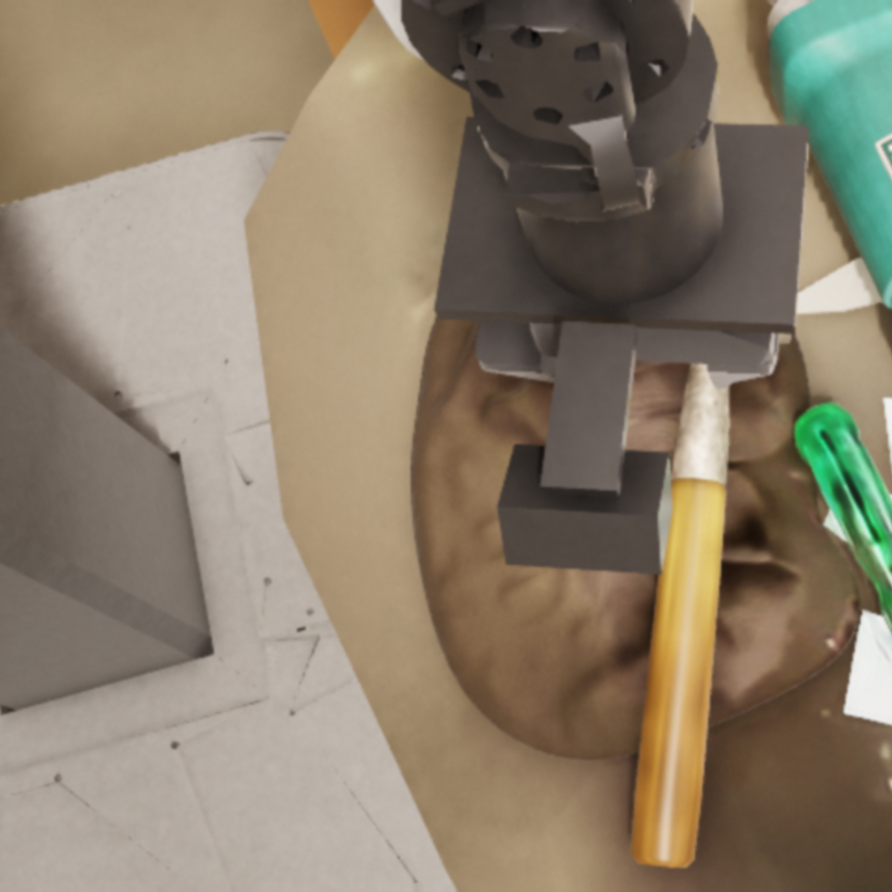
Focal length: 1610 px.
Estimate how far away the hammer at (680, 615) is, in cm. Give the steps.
True size ≈ 2.3 cm
Edges: (654, 612), (715, 619)
Size in pixels = √((715 - 654)² + (619 - 612)²) = 61 px
Depth = focal length × true size / size in pixels = 1610 × 2.3 / 61 = 60.7 cm
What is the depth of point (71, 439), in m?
0.76
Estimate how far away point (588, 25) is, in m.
0.33
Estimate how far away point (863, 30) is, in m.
0.62
